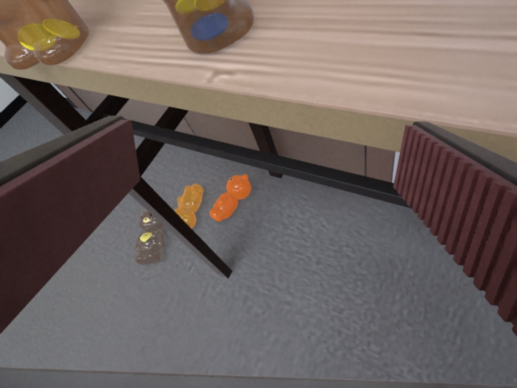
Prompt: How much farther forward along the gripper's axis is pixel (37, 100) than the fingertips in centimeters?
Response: 28.2

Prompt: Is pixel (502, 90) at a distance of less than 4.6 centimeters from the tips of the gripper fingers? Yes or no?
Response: no

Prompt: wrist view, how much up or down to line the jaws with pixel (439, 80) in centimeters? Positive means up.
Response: +1.6

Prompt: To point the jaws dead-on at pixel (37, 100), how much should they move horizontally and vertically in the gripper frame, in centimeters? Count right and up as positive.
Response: [-27.6, -3.3]

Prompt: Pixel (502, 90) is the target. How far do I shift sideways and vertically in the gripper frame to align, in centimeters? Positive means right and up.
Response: [+10.4, +1.4]

